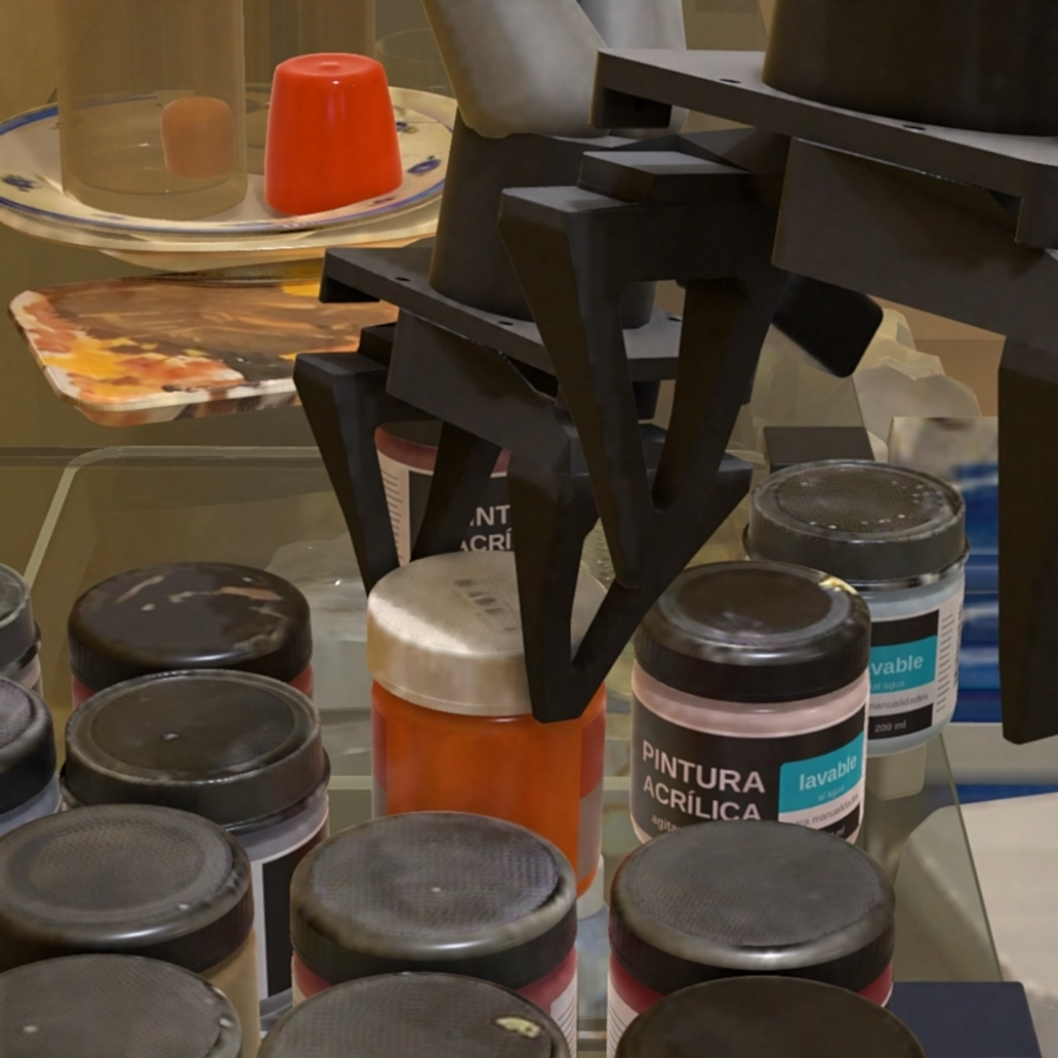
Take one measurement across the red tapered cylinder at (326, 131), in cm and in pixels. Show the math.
True span ~ 5.9 cm
Edge pixels: (266, 141), (395, 121)
Span in the image = sqrt((395 - 266)**2 + (141 - 121)**2) = 131 px
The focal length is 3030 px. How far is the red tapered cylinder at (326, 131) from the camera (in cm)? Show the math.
Depth = focal length * true span / span in the image = 3030 * 5.9 / 131 = 136.5 cm
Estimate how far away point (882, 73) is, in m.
0.50
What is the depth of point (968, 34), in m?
0.49
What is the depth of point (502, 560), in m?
0.81
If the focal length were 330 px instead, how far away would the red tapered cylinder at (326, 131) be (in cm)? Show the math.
Depth = focal length * true span / span in the image = 330 * 5.9 / 131 = 14.9 cm
